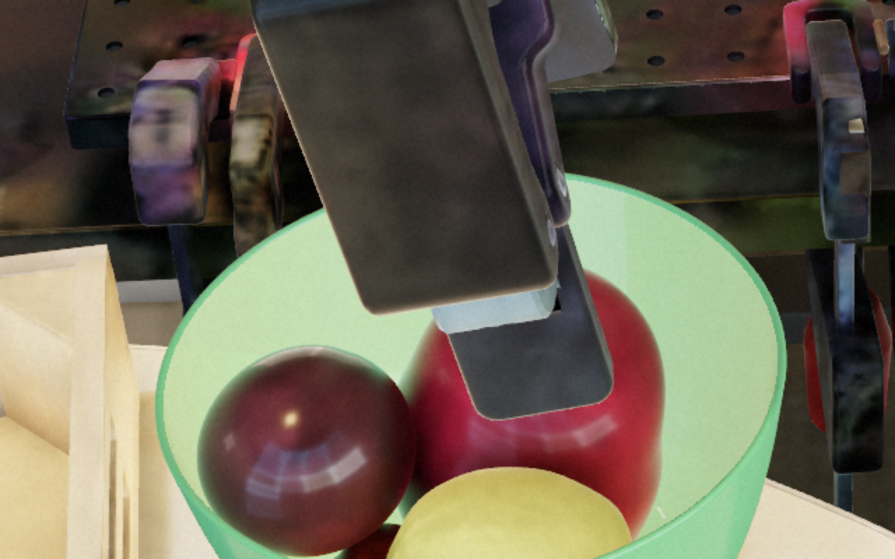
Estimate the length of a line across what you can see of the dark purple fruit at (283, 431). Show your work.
Real size ≈ 5.2 cm
Endpoints: (221, 390), (396, 507)
Apparent size = √((396 - 221)² + (507 - 390)²) = 211 px
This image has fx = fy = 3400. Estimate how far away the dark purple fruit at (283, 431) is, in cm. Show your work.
Distance = focal length · real size / apparent size = 3400 · 5.2 / 211 = 83.8 cm
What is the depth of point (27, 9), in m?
1.163
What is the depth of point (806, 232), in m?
1.057
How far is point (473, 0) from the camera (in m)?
0.447
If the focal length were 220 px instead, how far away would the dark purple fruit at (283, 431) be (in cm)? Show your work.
Distance = focal length · real size / apparent size = 220 · 5.2 / 211 = 5.4 cm
